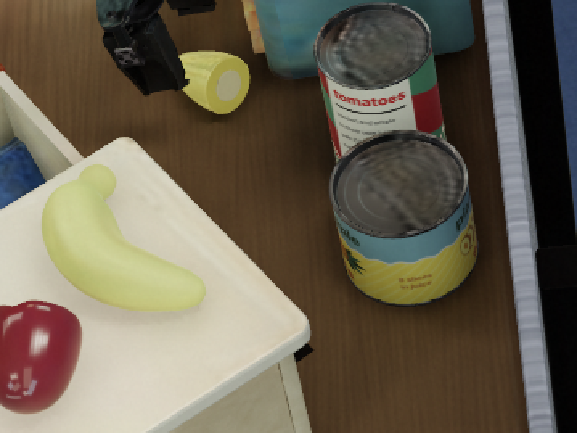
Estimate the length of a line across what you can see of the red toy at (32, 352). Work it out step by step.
True size ~ 4.9 cm
Edge pixels: (32, 299), (32, 415)
Size in pixels = 415 - 299 = 116 px
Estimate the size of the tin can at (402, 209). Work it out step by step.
True size ~ 8.4 cm
Edge pixels: (390, 130), (417, 305)
Size in pixels = sqrt((417 - 390)**2 + (305 - 130)**2) = 177 px
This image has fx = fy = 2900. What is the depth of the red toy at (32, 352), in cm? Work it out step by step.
Depth = focal length * true size / size in pixels = 2900 * 4.9 / 116 = 122.5 cm
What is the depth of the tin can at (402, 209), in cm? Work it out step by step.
Depth = focal length * true size / size in pixels = 2900 * 8.4 / 177 = 137.6 cm
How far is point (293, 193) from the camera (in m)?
1.442
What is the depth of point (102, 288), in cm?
126.0
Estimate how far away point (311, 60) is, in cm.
147.2
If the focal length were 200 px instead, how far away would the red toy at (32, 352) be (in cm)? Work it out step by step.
Depth = focal length * true size / size in pixels = 200 * 4.9 / 116 = 8.4 cm
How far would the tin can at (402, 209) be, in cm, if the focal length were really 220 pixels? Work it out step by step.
Depth = focal length * true size / size in pixels = 220 * 8.4 / 177 = 10.4 cm
